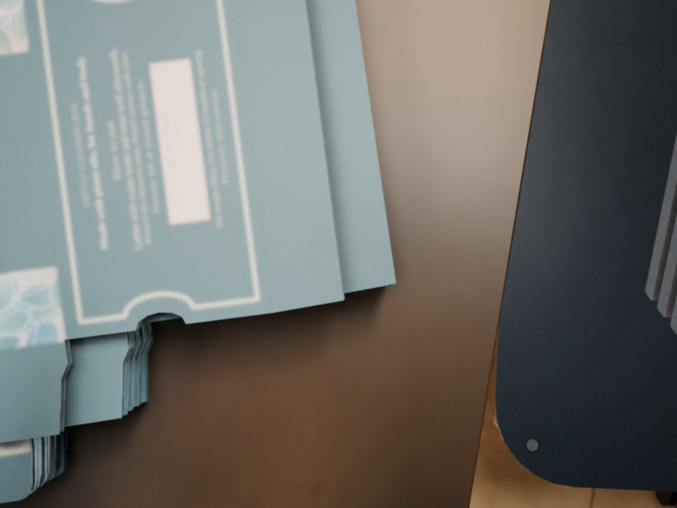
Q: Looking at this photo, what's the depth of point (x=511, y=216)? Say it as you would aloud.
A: Twenty-one centimetres
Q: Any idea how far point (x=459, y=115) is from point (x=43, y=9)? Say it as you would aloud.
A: Ten centimetres
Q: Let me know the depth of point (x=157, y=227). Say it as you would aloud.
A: Eighteen centimetres
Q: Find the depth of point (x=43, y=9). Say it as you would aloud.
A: Eighteen centimetres
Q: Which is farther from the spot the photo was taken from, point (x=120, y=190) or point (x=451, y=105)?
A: Point (x=451, y=105)
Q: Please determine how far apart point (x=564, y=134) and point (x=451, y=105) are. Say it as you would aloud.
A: Fifty-four centimetres
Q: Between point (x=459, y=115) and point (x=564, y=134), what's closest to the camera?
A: Point (x=459, y=115)
